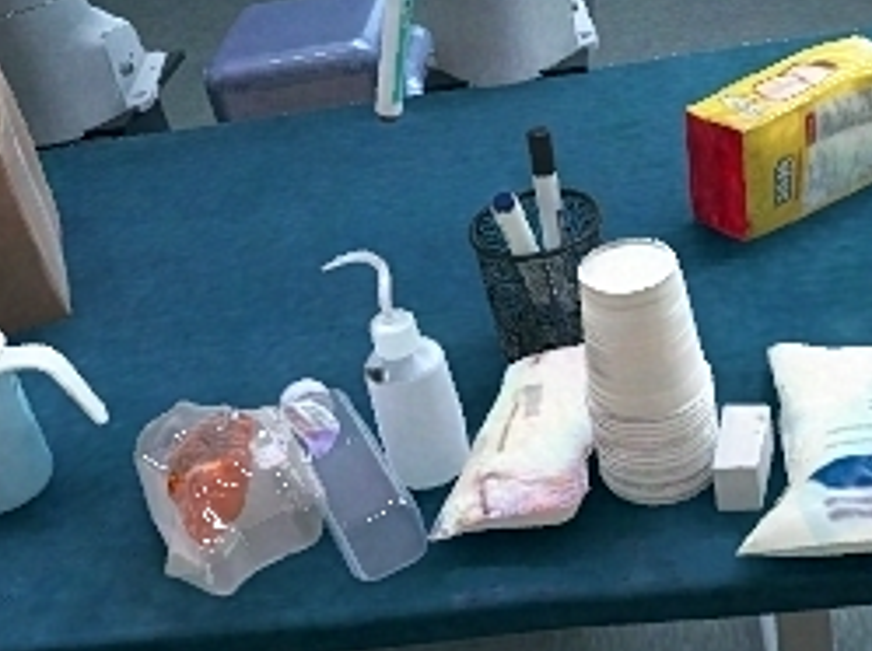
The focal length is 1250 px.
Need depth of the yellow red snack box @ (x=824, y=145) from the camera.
about 0.927 m
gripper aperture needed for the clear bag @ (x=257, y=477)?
about 0.097 m
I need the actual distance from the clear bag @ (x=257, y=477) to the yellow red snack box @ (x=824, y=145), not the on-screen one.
about 0.483 m
